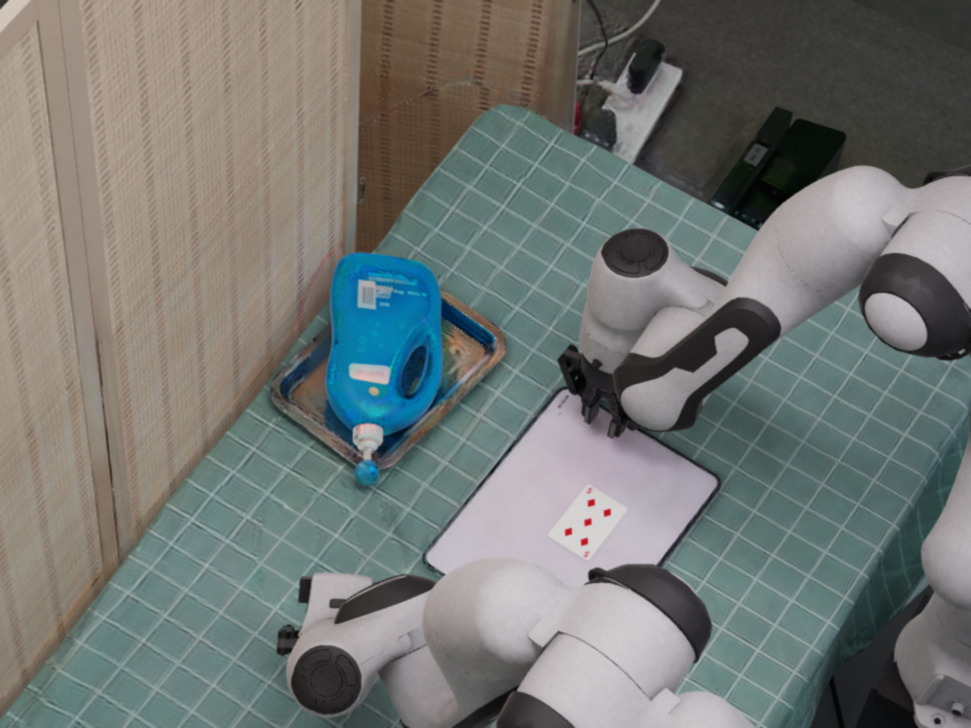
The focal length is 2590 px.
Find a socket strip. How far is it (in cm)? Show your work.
Pixel: (627, 110)
Opposite edges: (603, 80), (661, 113)
Apparent span = sqrt((661 - 603)**2 + (113 - 80)**2) = 67 px
Actual span ~ 11.2 cm
Depth = focal length * actual span / apparent span = 2590 * 11.2 / 67 = 433.0 cm
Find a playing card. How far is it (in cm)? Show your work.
Pixel: (587, 537)
Opposite edges: (569, 507), (606, 537)
Apparent span = sqrt((606 - 569)**2 + (537 - 507)**2) = 48 px
Actual span ~ 5.6 cm
Depth = focal length * actual span / apparent span = 2590 * 5.6 / 48 = 302.2 cm
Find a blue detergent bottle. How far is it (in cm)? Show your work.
Pixel: (374, 398)
Opposite edges: (327, 367), (441, 373)
Apparent span = sqrt((441 - 327)**2 + (373 - 367)**2) = 114 px
Actual span ~ 13.5 cm
Depth = focal length * actual span / apparent span = 2590 * 13.5 / 114 = 306.7 cm
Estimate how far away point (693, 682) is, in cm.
288.6
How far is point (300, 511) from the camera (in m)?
2.98
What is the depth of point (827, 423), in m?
3.09
